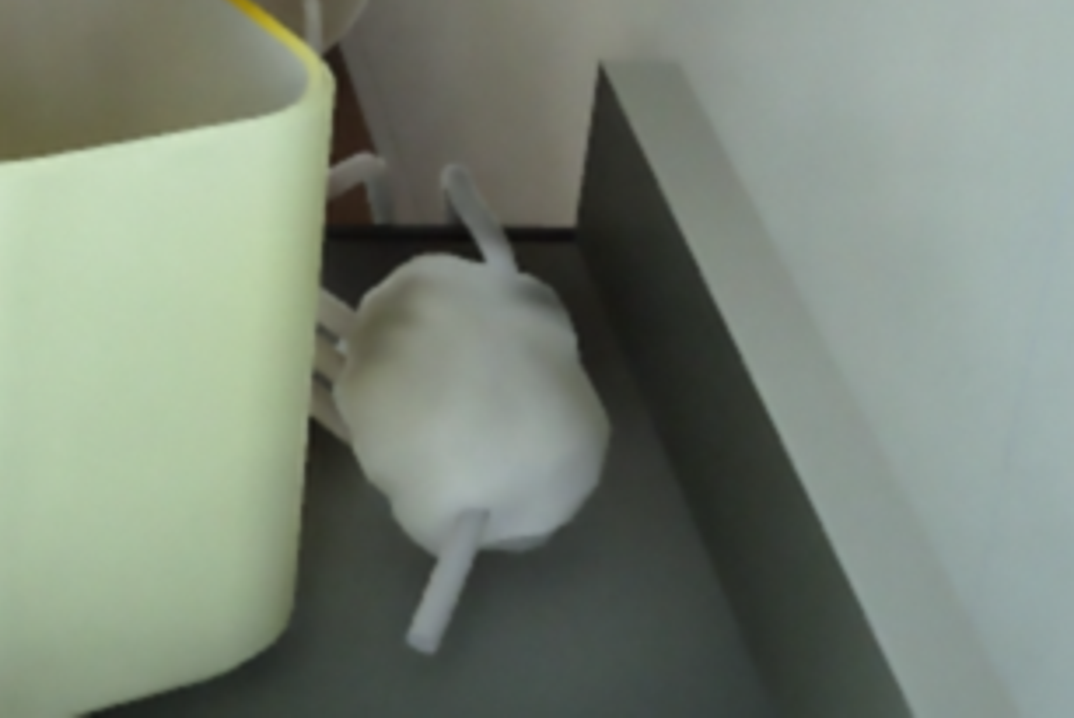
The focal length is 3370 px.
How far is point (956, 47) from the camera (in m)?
0.705
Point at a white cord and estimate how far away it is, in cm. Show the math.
Location: (428, 351)
Opposite edges: (354, 446), (576, 350)
Span in pixels = √((576 − 354)² + (446 − 350)²) = 242 px
Real span ≈ 5.8 cm
Distance = focal length × real span ÷ span in pixels = 3370 × 5.8 ÷ 242 = 80.8 cm
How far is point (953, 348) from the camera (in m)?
0.704
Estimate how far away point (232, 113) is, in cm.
73.6
